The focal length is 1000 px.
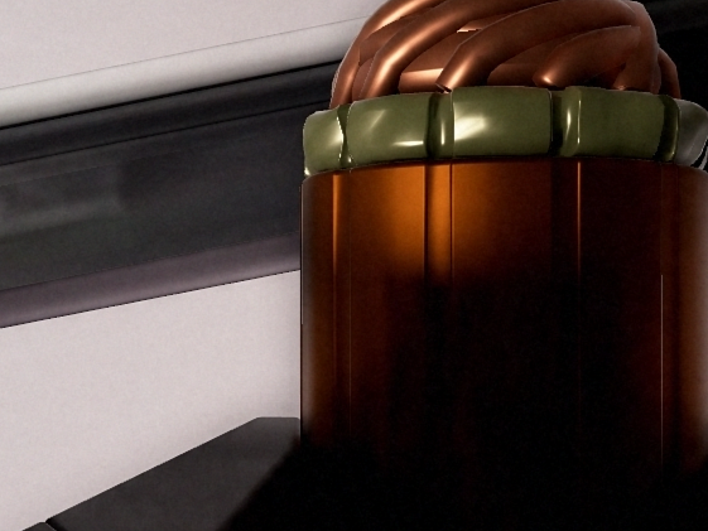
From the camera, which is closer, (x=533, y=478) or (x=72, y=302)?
(x=533, y=478)

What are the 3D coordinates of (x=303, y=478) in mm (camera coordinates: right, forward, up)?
(-4, 77, -16)

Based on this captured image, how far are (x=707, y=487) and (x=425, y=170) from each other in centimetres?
3.1

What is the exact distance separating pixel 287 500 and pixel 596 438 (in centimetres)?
2.1

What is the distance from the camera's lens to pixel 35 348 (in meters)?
0.097

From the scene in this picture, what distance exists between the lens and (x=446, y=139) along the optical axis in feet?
0.221

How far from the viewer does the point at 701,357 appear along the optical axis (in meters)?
0.071

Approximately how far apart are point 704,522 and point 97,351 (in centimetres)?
5.7

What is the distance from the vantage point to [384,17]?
74mm

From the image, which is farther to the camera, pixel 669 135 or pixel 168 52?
pixel 168 52

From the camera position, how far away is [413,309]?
0.220ft

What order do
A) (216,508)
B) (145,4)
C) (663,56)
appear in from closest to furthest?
(216,508) < (663,56) < (145,4)

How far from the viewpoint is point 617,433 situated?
0.066 m

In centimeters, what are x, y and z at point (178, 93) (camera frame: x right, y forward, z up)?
(-1.7, 9.8, 1.7)

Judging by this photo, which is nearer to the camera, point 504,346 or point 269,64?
point 504,346

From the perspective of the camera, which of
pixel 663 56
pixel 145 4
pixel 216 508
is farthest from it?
pixel 145 4

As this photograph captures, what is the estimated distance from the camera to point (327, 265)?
7.3cm

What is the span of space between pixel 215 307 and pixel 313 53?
2.6 centimetres

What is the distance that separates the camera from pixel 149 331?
9.7 cm

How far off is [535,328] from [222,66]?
0.046 meters

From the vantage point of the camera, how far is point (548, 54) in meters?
0.069

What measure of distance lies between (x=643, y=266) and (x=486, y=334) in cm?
1.2

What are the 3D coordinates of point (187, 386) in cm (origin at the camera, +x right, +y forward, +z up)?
(-1.6, 9.7, -1.2)
